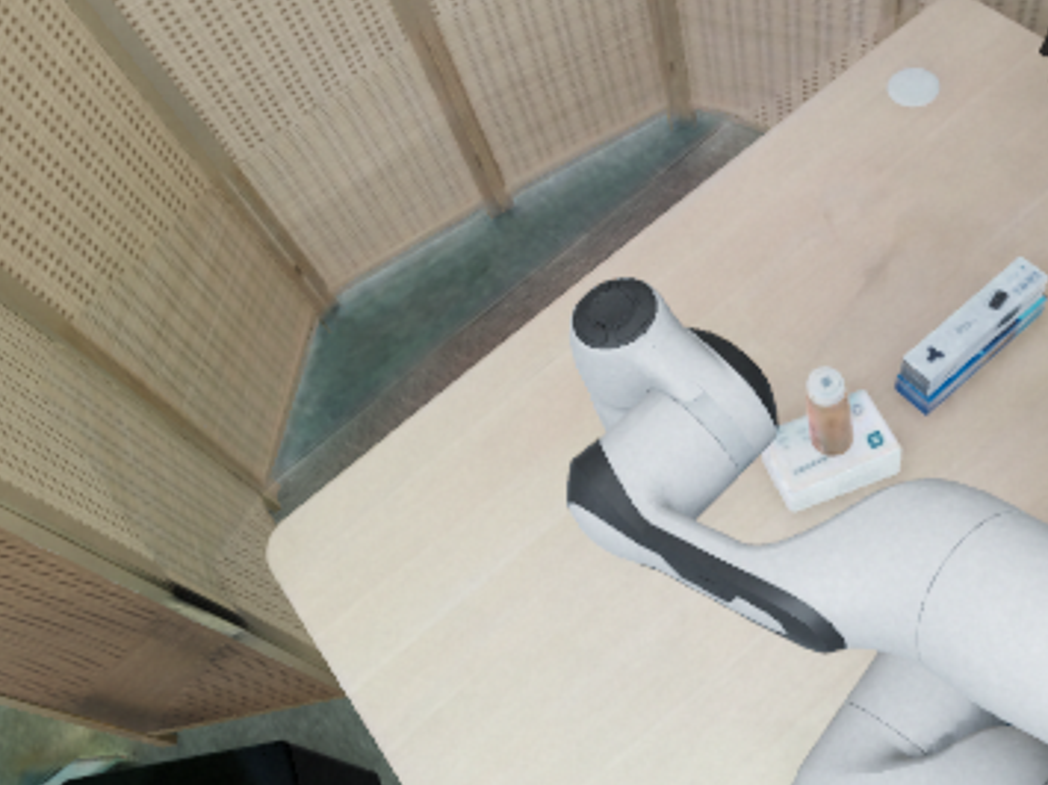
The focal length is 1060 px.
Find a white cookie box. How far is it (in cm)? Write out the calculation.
Position in the image: (972, 320)
Endpoints: (909, 382), (1038, 268)
Apparent size = sqrt((1038 - 909)**2 + (382 - 268)**2) = 172 px
Real size ~ 21.5 cm
Distance from the camera = focal length * real size / apparent size = 1060 * 21.5 / 172 = 132.5 cm
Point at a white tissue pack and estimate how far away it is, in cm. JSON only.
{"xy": [792, 479], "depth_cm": 127.7}
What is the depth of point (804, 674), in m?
1.24
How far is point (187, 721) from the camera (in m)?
2.02
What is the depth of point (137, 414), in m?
1.83
